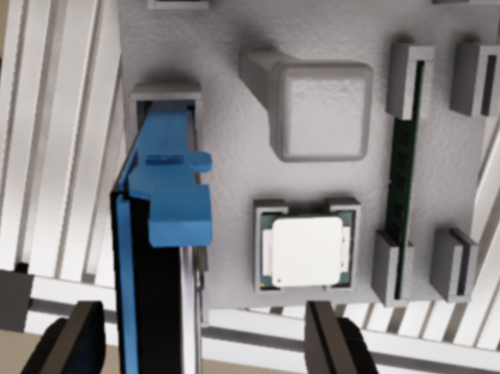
Along where the gripper points, the separation between its tips and the point at <204, 343> is 0.144 metres.
Along where the gripper points, the separation between its tips and the green ram stick at <396, 200> is 0.135 metres.
Along where the gripper points, the separation between its tips and the point at <269, 1> is 0.143 metres.
Along where the gripper points, the separation between its tips and the processor chip at <325, 259> is 0.126 metres.
Along where the gripper points, the separation between its tips and the point at <12, 162> is 0.137 metres.
Along its own axes, the gripper should go toward the point at <12, 162> by 0.114 metres left and 0.013 metres up.
In the wrist camera image, pointing straight at the point at <204, 343> requires the gripper to move down.
